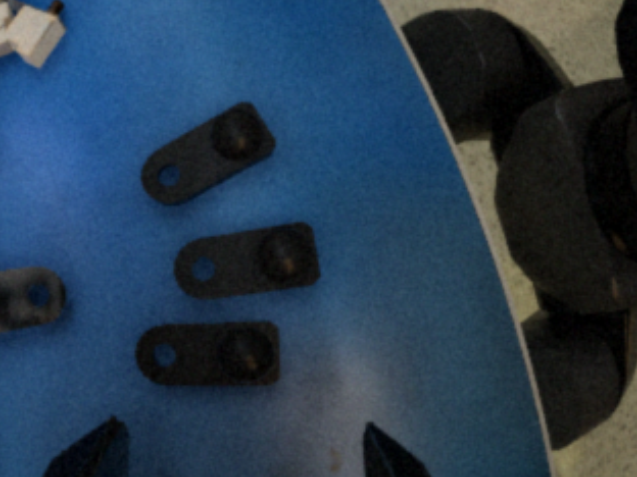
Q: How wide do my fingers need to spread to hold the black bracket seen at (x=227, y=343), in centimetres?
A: about 1.9 cm
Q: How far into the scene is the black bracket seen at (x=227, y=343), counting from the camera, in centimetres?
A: about 13.1 cm
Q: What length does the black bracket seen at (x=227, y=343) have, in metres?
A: about 0.044 m
